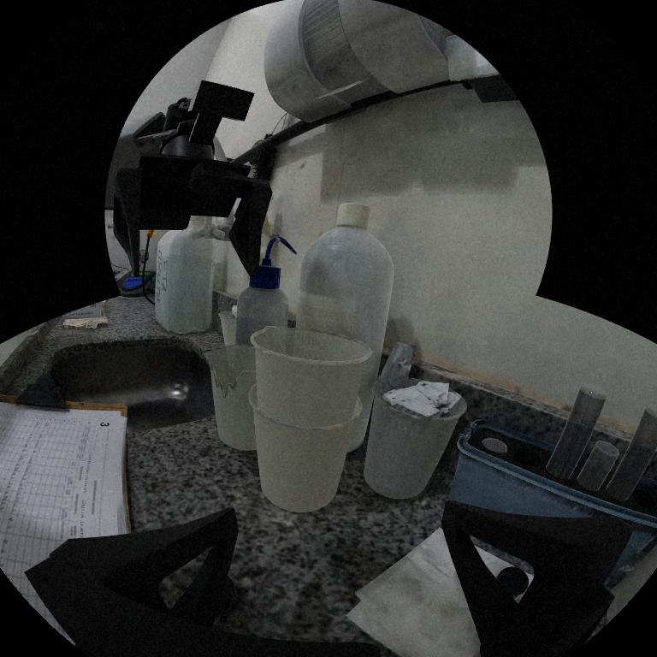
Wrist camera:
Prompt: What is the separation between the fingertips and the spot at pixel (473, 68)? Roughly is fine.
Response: 35 centimetres

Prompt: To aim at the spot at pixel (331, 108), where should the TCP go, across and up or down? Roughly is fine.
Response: left 0 centimetres, up 39 centimetres

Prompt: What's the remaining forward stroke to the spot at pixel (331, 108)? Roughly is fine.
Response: 21 centimetres

